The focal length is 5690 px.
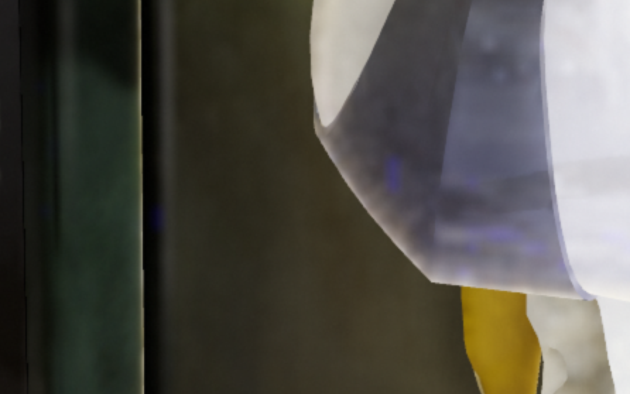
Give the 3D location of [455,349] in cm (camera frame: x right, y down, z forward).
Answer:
(3.6, 3.9, 145.9)

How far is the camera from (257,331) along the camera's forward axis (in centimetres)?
140.8

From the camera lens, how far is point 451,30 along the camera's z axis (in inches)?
36.06

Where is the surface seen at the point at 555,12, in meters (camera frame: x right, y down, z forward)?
(0.038, -0.030, 0.910)

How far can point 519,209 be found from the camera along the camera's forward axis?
93.6 cm

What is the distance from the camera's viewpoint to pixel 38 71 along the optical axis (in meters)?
1.332

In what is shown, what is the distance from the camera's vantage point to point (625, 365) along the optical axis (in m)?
1.384

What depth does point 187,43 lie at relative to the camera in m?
1.353

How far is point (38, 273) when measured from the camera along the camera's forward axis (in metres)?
1.360

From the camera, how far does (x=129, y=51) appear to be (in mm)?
1341

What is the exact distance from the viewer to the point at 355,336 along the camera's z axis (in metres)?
1.432

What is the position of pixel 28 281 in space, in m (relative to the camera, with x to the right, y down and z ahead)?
(-0.069, 0.020, 1.364)

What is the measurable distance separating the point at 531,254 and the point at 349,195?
0.466 meters
